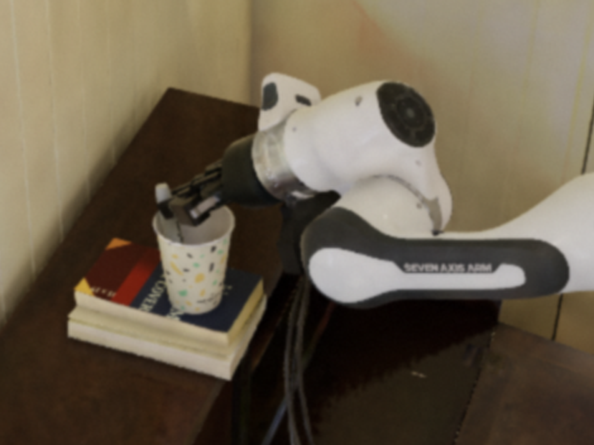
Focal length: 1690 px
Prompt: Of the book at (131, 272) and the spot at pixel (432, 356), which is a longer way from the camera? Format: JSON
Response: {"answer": "spot at pixel (432, 356)"}

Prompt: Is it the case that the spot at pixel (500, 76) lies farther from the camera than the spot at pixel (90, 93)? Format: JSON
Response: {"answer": true}

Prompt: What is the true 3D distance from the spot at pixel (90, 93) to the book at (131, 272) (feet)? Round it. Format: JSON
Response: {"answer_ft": 1}

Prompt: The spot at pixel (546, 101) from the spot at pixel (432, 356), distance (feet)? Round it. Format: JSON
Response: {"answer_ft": 2}

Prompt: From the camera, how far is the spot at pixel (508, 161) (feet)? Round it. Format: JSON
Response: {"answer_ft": 9}

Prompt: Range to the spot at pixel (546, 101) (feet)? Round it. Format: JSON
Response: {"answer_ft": 9}

